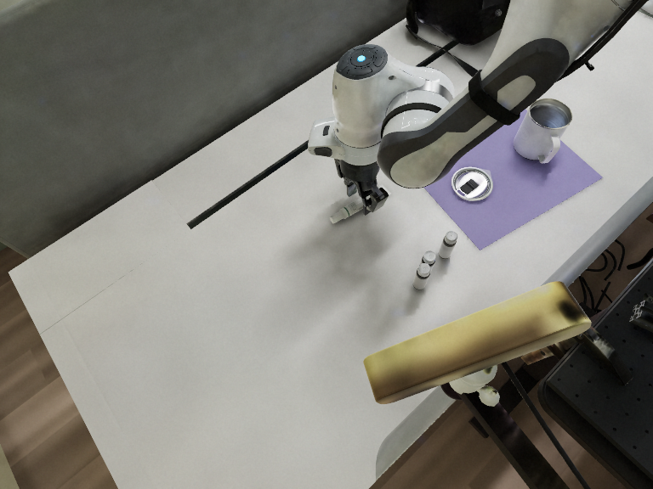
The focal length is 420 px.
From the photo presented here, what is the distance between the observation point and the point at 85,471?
4.420 ft

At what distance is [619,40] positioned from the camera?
3.518ft

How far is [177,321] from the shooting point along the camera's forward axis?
802 millimetres

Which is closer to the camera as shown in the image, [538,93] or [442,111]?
[538,93]

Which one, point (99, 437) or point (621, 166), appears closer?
point (99, 437)

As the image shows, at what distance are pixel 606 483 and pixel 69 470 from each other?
5.476ft

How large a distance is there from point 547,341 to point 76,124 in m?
0.840

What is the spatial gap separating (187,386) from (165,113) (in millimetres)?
563

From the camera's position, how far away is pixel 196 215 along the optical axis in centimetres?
91.0

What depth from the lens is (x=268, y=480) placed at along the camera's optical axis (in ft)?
2.196

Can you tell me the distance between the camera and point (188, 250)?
87.1cm

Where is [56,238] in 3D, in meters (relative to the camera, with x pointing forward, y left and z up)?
(0.922, 0.596, 0.014)

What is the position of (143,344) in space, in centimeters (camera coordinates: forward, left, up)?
(78.5, 34.5, -18.8)

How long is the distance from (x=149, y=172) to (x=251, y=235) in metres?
0.310

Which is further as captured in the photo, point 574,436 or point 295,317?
point 295,317

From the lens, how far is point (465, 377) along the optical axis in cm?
36.4

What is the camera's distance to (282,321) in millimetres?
788
